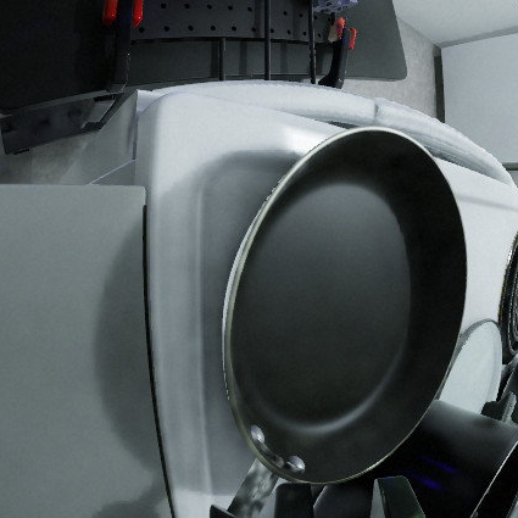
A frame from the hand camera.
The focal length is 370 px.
Fingertips to pixel [475, 467]: how far?
A. 1353 millimetres
B. 178 millimetres
C. 688 millimetres
D. 350 millimetres
=> B
Fingertips to the small black frying pan at [365, 211]: how far?
A. 306 millimetres
B. 183 millimetres
=> B
Fingertips to pixel [29, 419]: how far?
A. 135 millimetres
B. 68 millimetres
=> A
Fingertips to pixel [106, 393]: how far?
A. 121 millimetres
B. 59 millimetres
C. 248 millimetres
=> A
